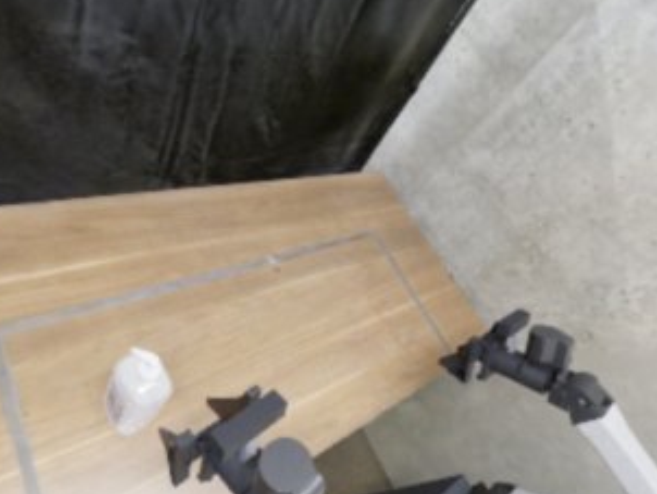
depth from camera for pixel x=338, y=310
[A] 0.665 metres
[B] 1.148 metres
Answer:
B
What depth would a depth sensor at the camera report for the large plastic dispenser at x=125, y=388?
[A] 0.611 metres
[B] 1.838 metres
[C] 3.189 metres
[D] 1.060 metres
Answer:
A
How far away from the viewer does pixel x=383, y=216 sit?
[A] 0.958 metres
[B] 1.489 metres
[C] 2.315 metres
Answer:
B
